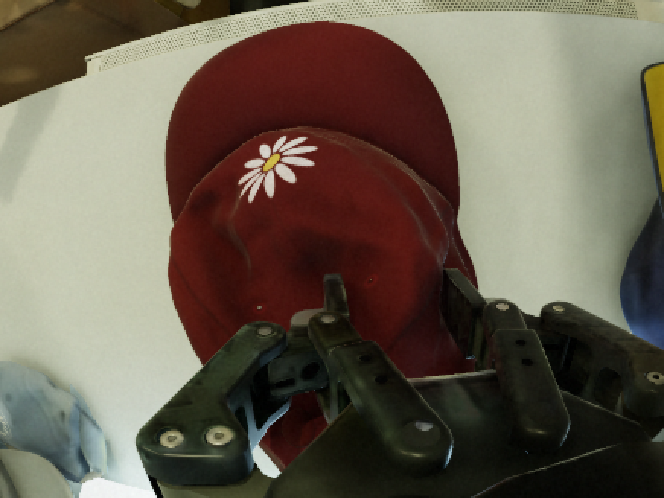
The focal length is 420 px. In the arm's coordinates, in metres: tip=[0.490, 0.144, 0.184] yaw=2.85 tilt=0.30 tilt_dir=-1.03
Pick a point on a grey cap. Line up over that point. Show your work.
Grey cap: pixel (6, 492)
Where the gripper would land: (400, 253)
Gap right in the image ≈ -0.376 m
Gap up in the image ≈ -0.240 m
Image right, in the arm's axes = (cos(yaw), sin(yaw)) = (cos(2.85), sin(2.85)) = (-0.958, 0.287)
Image up, in the arm's axes = (-sin(yaw), cos(yaw)) = (-0.287, -0.958)
Move = gap right × image right + gap up × image up = -0.376 × (-0.958, 0.287) + (-0.240) × (-0.287, -0.958) = (0.429, 0.122) m
Goal = tip + move = (0.490, 0.144) + (0.429, 0.122) = (0.919, 0.266) m
Length of the move = √(0.429² + 0.122²) = 0.446 m
Lined up before the move (within 0.02 m)? 0.446 ≥ 0.02, so no
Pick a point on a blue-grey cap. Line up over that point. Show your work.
Blue-grey cap: pixel (60, 433)
Where the gripper would land: (400, 253)
Gap right in the image ≈ -0.339 m
Gap up in the image ≈ -0.189 m
Image right, in the arm's axes = (cos(yaw), sin(yaw)) = (cos(2.85), sin(2.85)) = (-0.958, 0.287)
Image up, in the arm's axes = (-sin(yaw), cos(yaw)) = (-0.287, -0.958)
Move = gap right × image right + gap up × image up = -0.339 × (-0.958, 0.287) + (-0.189) × (-0.287, -0.958) = (0.379, 0.084) m
Goal = tip + move = (0.490, 0.144) + (0.379, 0.084) = (0.869, 0.228) m
Length of the move = √(0.379² + 0.084²) = 0.388 m
Lined up before the move (within 0.02 m)? 0.388 ≥ 0.02, so no
